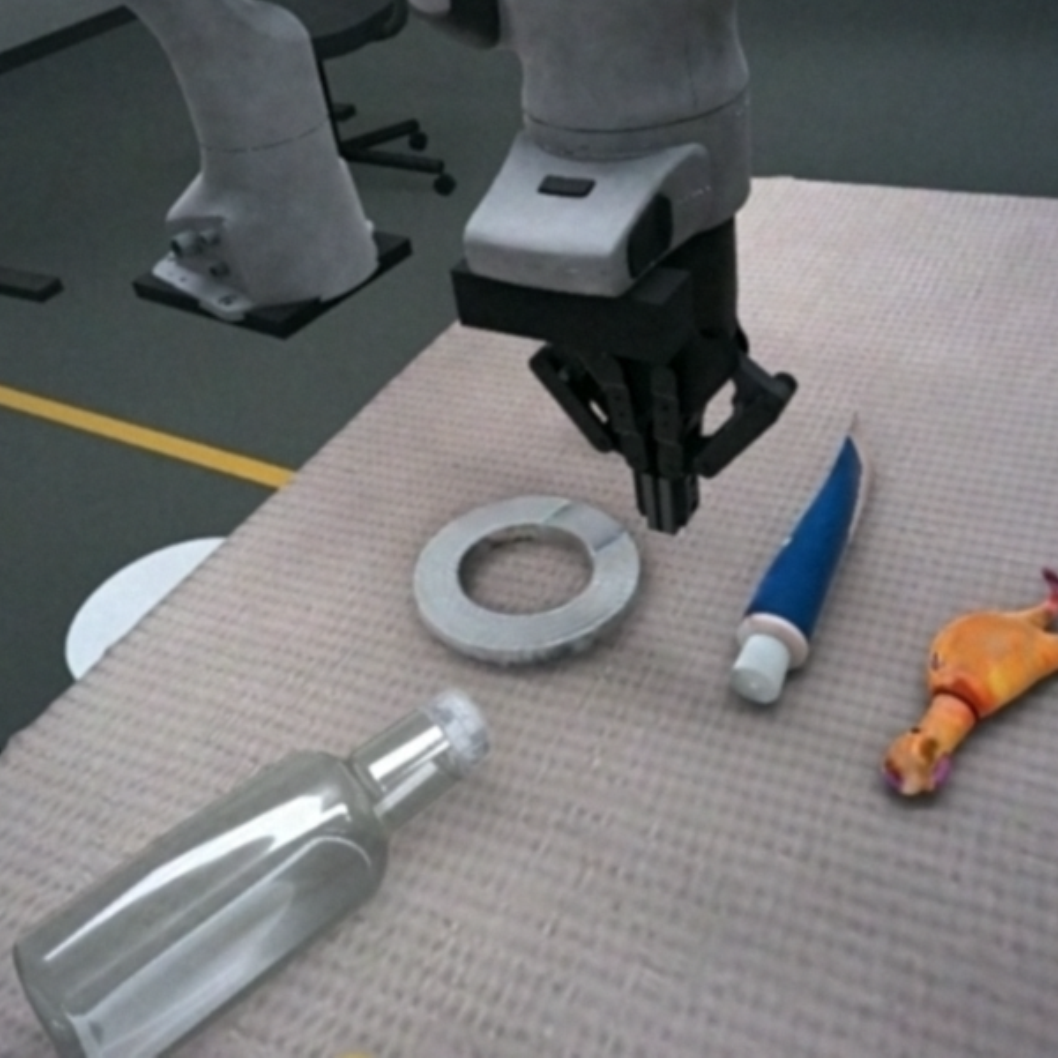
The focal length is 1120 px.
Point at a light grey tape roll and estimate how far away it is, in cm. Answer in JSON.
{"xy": [619, 568], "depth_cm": 63.4}
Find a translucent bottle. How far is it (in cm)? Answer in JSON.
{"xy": [330, 854], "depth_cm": 46.2}
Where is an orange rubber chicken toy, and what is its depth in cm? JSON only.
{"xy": [981, 681], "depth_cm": 51.8}
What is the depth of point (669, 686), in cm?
57.4
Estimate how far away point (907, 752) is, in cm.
49.9
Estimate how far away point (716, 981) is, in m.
0.45
